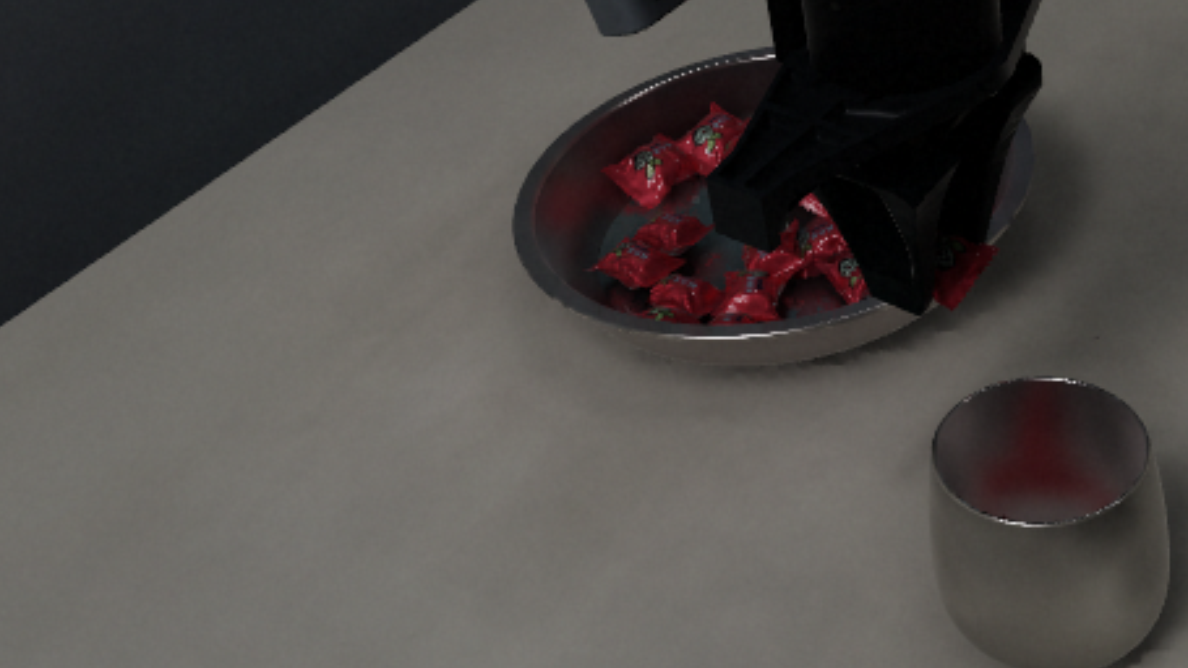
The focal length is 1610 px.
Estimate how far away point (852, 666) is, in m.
0.523
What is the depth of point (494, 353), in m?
0.698
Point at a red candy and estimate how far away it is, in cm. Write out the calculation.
Position in the image: (956, 277)
Endpoints: (949, 307), (968, 240)
Span in pixels = sqrt((968 - 949)^2 + (307 - 240)^2) = 70 px
True span ≈ 2.4 cm
Distance = focal length * true span / span in pixels = 1610 * 2.4 / 70 = 55.2 cm
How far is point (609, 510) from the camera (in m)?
0.604
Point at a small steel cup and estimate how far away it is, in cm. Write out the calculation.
Position in the image: (1095, 557)
Endpoints: (930, 525), (1166, 525)
Span in pixels = 1166 - 930 = 236 px
True span ≈ 7.1 cm
Distance = focal length * true span / span in pixels = 1610 * 7.1 / 236 = 48.4 cm
